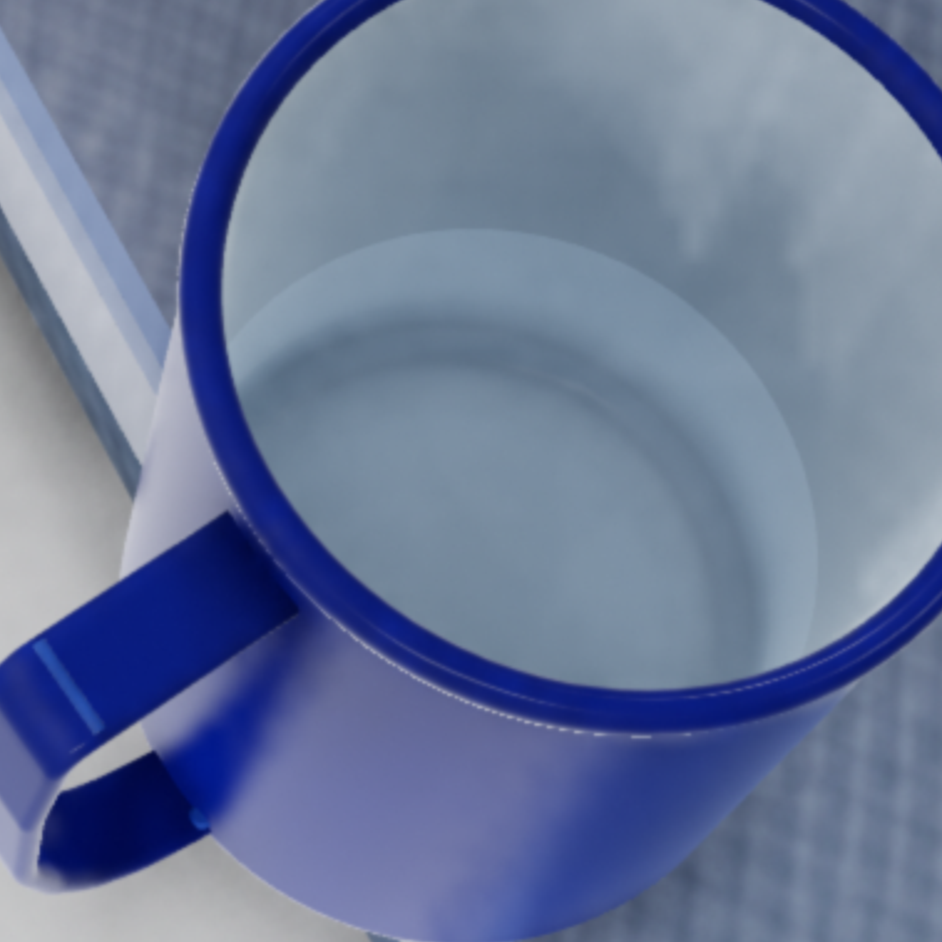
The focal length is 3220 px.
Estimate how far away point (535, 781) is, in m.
0.273
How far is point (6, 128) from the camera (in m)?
0.365
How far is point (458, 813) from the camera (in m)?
0.285
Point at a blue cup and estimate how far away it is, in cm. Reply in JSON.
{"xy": [543, 346], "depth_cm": 35.4}
